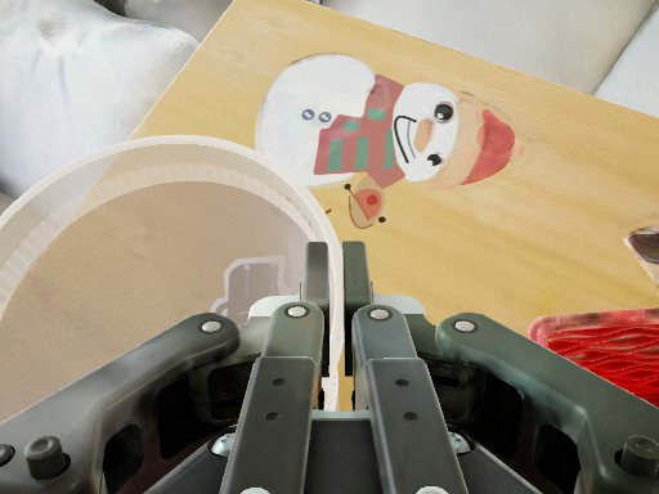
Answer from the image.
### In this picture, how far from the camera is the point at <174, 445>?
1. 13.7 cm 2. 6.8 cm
1

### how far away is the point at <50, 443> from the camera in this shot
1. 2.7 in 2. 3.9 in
2

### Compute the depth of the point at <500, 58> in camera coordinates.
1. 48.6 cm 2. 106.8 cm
2

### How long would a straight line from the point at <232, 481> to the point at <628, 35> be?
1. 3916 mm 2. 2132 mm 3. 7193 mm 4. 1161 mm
4

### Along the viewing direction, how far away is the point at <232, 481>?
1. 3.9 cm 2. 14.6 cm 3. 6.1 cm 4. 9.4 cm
4

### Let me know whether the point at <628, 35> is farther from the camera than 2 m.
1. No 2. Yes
1

